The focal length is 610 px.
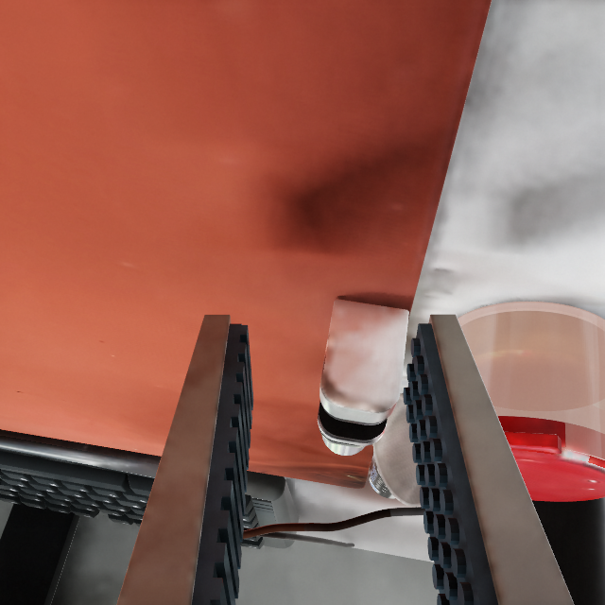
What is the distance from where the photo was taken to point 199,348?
0.310ft

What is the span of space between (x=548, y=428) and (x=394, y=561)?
49.2cm

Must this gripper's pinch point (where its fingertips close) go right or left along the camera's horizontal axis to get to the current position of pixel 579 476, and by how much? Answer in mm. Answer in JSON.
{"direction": "right", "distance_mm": 52}

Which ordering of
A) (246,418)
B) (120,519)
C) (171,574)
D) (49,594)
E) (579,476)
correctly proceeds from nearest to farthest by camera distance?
(171,574) < (246,418) < (579,476) < (120,519) < (49,594)

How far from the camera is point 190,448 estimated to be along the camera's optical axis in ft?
0.263

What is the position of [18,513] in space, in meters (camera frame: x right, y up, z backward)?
(-0.260, -0.194, -0.560)

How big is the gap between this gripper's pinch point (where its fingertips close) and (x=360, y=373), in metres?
0.022

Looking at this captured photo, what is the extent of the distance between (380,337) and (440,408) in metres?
0.044

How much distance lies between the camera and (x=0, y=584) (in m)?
0.532

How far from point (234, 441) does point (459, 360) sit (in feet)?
0.118

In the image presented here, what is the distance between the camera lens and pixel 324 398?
125 mm

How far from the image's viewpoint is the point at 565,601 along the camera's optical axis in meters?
0.065

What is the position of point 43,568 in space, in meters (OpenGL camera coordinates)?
(-0.228, -0.234, -0.536)

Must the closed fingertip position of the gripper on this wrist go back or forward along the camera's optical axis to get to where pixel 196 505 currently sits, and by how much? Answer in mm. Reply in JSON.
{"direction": "back", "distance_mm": 32}

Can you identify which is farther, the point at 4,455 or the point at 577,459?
the point at 4,455

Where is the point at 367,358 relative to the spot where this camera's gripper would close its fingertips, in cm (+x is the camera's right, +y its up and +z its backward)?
(0.9, 0.0, -2.2)

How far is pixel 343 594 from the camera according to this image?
21.67 inches

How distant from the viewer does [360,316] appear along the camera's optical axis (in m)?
0.132

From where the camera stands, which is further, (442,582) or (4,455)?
(4,455)

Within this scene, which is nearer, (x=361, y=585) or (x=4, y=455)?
(x=4, y=455)

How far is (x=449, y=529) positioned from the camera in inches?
2.96

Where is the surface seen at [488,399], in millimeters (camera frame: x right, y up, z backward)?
(26, -14, -87)

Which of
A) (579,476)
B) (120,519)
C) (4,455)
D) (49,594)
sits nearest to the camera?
(579,476)

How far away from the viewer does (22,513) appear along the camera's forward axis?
560 mm

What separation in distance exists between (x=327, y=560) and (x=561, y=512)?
1.396ft

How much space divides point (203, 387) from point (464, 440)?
3.7 cm
